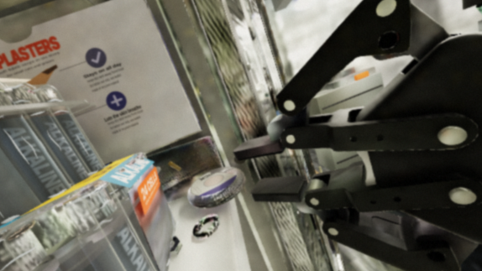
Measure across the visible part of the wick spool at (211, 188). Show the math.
True size ~ 4.2 cm
Edges: (188, 201), (243, 173)
Size in pixels = sqrt((243 - 188)**2 + (201 - 173)**2) = 62 px
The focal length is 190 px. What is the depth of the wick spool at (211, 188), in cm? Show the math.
Depth = focal length * true size / size in pixels = 190 * 4.2 / 62 = 12.9 cm
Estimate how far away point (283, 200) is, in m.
0.120
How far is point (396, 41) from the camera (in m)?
0.068
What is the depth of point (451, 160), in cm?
7.0
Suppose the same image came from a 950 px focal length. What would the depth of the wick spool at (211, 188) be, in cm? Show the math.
Depth = focal length * true size / size in pixels = 950 * 4.2 / 62 = 64.4 cm
